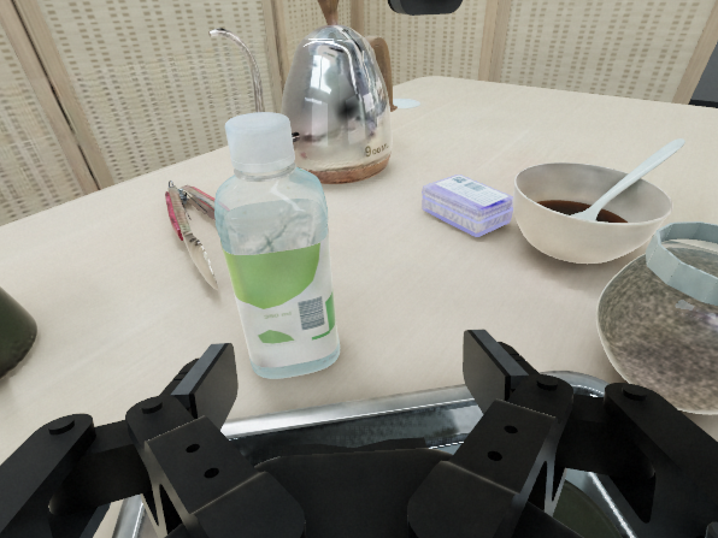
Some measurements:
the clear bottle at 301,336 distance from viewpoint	224 millimetres
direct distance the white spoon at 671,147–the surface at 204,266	410 millimetres
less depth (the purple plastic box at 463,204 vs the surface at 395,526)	the surface at 395,526
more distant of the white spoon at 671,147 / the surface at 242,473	the white spoon at 671,147
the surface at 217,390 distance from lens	122 millimetres
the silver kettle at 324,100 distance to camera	419 millimetres
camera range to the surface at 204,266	295 millimetres
